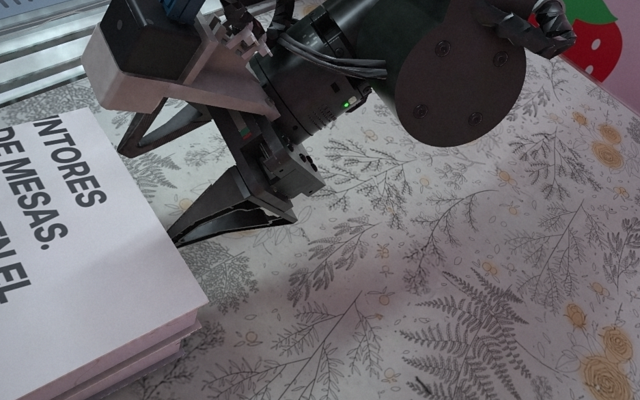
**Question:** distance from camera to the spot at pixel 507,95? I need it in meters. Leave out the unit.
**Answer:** 0.225

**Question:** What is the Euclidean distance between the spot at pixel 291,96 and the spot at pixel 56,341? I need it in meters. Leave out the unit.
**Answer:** 0.168

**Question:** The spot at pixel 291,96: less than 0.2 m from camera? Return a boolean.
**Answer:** False

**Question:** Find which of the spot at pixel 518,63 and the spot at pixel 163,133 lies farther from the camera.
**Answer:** spot at pixel 163,133

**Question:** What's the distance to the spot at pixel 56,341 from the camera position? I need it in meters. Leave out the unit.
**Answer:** 0.241

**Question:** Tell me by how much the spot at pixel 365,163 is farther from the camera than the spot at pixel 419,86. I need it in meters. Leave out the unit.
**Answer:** 0.260

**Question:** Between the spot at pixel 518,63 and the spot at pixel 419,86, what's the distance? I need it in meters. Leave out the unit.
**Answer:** 0.042

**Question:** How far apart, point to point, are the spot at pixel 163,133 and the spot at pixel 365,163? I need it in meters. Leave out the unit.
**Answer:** 0.195

